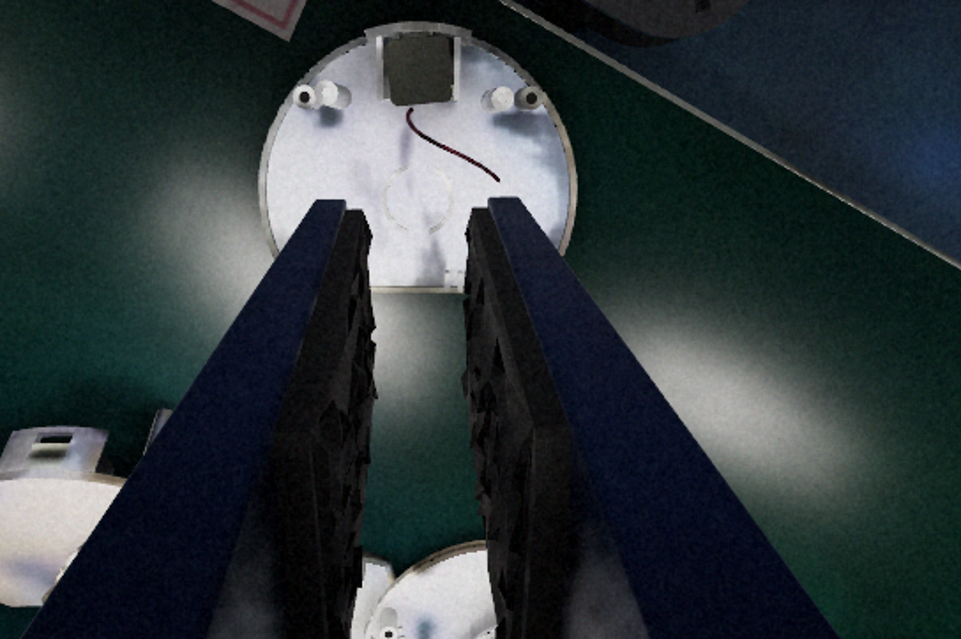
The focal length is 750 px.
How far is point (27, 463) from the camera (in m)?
0.186
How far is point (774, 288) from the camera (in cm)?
21.1
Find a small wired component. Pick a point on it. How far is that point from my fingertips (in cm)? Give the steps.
Where the fingertips would meet: at (418, 306), depth: about 9.2 cm
Small wired component: at (428, 75), depth: about 17.8 cm
Ahead = object depth - fingertip depth = 17.8 - 9.2 = 8.6 cm
Right of the fingertips: about 0.1 cm
Down from the fingertips: about -6.1 cm
Total distance = sqrt(ahead^2 + right^2 + down^2) = sqrt(8.6^2 + 0.1^2 + (-6.1)^2) = 10.5 cm
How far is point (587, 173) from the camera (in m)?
0.201
